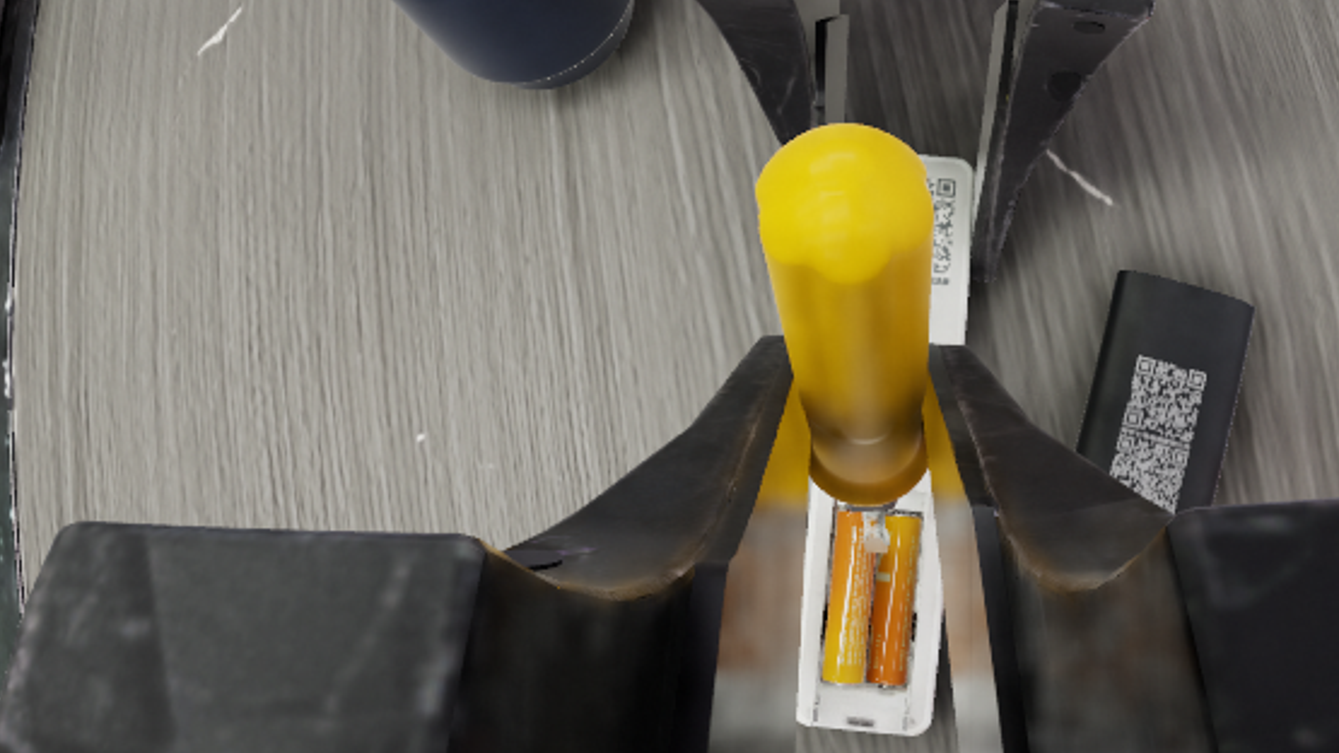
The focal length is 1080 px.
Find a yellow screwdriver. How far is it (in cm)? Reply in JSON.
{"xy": [857, 336], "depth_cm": 10.3}
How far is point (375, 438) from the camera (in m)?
0.302
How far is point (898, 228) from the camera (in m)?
0.092
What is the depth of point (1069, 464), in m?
0.098
